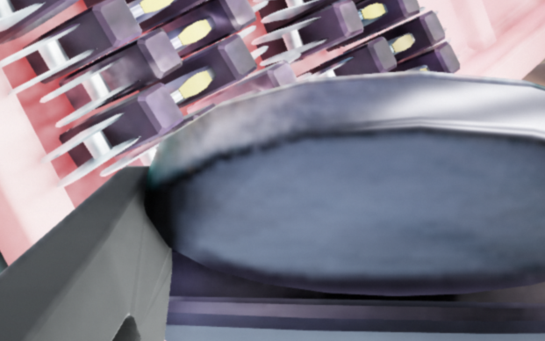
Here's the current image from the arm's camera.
<question>is the spot at pixel [390, 155] more distant from the lens than the spot at pixel [256, 22]</question>
<answer>nope</answer>
<question>Quick one: depth of the spot at pixel [372, 89]? Roughly is fine. Tell me briefly.</question>
<answer>The camera is 7 cm from the spot at pixel [372, 89].</answer>
<question>Pick the farther one: the spot at pixel [42, 253] or the spot at pixel [225, 333]. Tell me briefly.</question>
<answer>Probably the spot at pixel [225, 333].</answer>
<question>Report the depth value at the spot at pixel [339, 99]. Roughly is fine. Tell me briefly.</question>
<answer>Around 7 cm.</answer>
<question>At what distance from the camera does the spot at pixel [133, 322] appear? Roughly is fine. Tell me briefly.</question>
<answer>Close to 9 cm.</answer>
